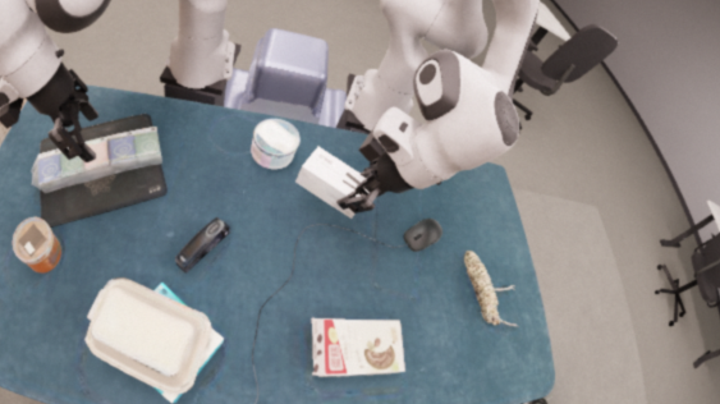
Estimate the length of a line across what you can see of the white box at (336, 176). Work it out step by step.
Physical span ~ 8.0 cm
Opposite edges: (322, 199), (345, 163)
Span in pixels = sqrt((345 - 322)**2 + (199 - 163)**2) = 43 px
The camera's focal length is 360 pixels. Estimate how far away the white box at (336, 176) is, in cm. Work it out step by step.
Distance from the camera = focal length * physical span / span in pixels = 360 * 8.0 / 43 = 67.0 cm
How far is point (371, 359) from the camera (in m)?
0.57
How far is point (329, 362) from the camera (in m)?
0.55
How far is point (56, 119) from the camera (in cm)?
37.8
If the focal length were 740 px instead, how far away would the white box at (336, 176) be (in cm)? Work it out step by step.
Distance from the camera = focal length * physical span / span in pixels = 740 * 8.0 / 43 = 137.7 cm
